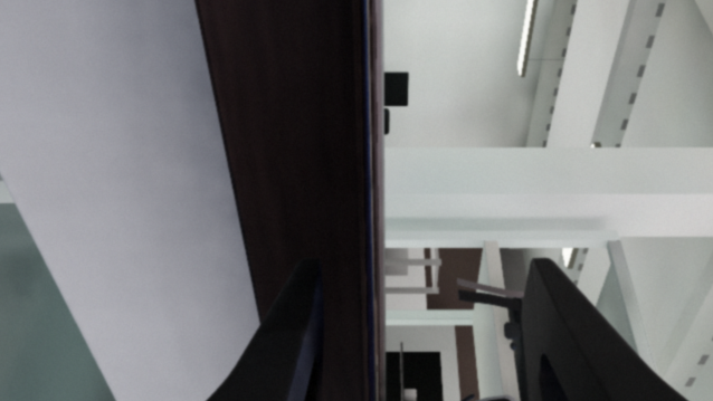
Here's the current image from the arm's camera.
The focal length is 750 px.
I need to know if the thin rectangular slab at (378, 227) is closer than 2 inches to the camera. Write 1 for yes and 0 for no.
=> 0
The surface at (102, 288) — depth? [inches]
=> About 8.0 inches
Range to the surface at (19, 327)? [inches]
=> About 62.9 inches
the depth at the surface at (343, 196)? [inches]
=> About 5.1 inches
